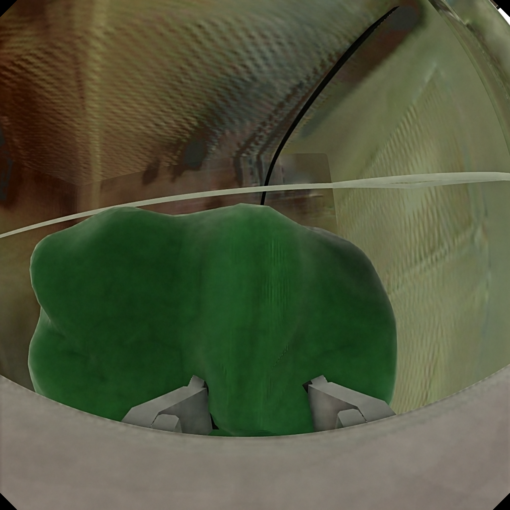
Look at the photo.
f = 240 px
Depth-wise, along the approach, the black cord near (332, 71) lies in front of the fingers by 12 cm.
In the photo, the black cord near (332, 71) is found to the right of the gripper.
